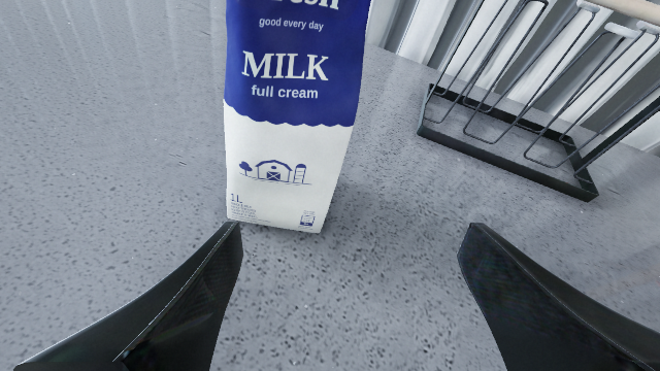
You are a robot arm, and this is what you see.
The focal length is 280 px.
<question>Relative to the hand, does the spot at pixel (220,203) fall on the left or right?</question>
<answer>left</answer>
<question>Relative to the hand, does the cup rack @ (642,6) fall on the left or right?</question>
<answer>right</answer>
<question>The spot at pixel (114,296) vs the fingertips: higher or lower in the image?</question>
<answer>lower</answer>
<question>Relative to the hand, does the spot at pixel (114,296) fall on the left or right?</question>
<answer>left</answer>
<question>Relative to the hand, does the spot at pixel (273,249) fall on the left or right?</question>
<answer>left</answer>
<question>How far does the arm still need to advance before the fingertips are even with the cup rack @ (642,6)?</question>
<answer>20.4 cm</answer>
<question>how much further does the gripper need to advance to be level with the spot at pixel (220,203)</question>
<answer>8.7 cm</answer>
